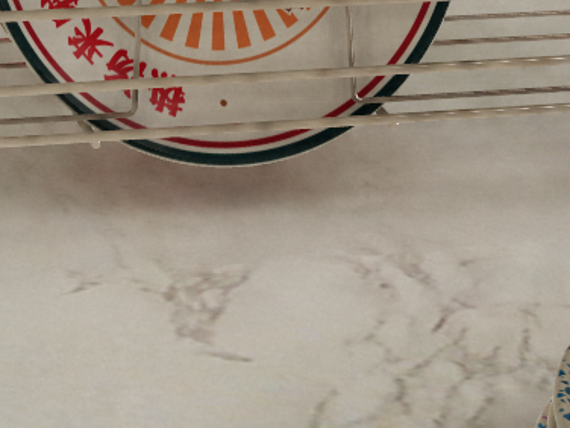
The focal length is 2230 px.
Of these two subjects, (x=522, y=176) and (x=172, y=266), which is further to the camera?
(x=522, y=176)

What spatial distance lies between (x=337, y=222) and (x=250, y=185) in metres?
0.044

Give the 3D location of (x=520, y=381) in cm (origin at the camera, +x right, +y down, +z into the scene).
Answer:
(7.3, 5.2, 69.1)

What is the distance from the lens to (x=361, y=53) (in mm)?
819

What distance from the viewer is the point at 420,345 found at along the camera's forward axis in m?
0.711

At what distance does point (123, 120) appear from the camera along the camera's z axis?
0.789m

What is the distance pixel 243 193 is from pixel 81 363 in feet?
0.501

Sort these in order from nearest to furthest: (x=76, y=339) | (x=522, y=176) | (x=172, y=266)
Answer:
1. (x=76, y=339)
2. (x=172, y=266)
3. (x=522, y=176)

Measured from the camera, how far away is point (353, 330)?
719mm

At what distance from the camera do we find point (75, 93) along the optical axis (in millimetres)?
783

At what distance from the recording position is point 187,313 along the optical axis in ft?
2.374

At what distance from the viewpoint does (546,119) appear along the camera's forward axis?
91.1cm

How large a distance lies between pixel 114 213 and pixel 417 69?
0.119 metres

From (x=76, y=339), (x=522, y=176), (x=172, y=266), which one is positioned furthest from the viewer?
(x=522, y=176)

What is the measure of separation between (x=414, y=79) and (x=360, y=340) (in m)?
0.257

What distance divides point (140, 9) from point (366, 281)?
4.66 inches

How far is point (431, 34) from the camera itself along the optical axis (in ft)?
2.683

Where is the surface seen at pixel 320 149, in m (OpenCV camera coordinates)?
(0.014, -0.025, 0.866)

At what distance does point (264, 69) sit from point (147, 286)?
11.2 centimetres

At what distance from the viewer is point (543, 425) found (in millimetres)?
625

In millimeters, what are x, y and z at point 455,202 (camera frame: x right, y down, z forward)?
(62, -4, 823)
